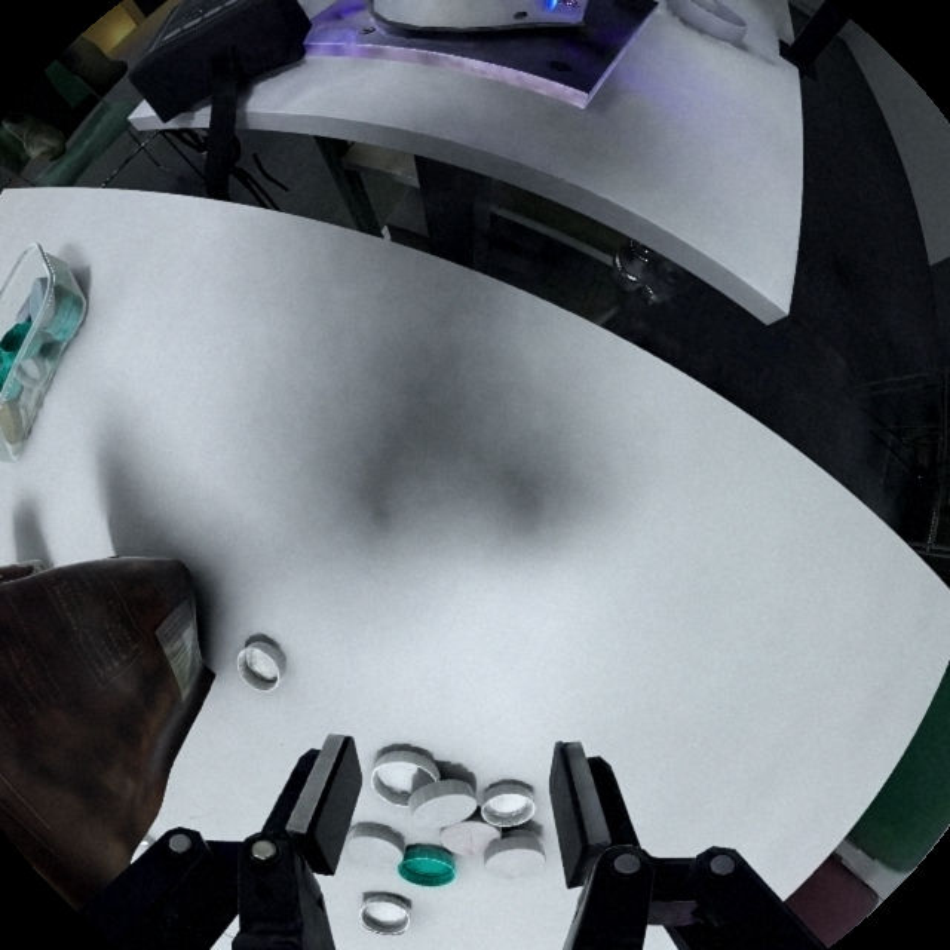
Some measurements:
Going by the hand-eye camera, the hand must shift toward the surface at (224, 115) up.
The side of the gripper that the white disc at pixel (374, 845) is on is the left.
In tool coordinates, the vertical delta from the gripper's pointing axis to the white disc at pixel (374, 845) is 6.8 inches down.
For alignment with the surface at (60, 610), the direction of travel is left.
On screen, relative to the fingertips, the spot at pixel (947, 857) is lower.
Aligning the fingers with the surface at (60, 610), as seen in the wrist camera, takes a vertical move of 0.6 inches up.
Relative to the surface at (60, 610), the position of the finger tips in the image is lower.
